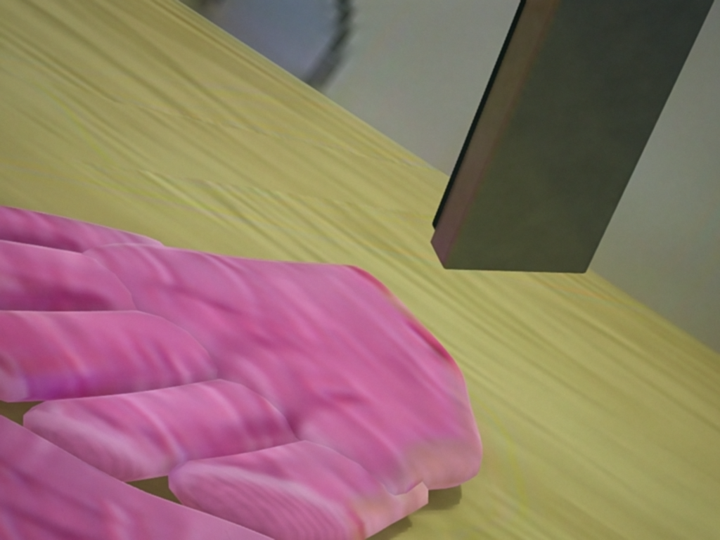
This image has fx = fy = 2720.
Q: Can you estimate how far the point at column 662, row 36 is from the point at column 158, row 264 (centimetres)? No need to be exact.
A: 21 centimeters
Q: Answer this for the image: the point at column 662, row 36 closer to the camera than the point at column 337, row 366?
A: yes
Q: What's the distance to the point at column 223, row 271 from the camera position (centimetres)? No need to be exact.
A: 57 centimeters
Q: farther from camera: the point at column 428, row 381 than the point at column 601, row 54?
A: yes
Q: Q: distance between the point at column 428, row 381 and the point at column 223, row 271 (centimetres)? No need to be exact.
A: 5 centimeters
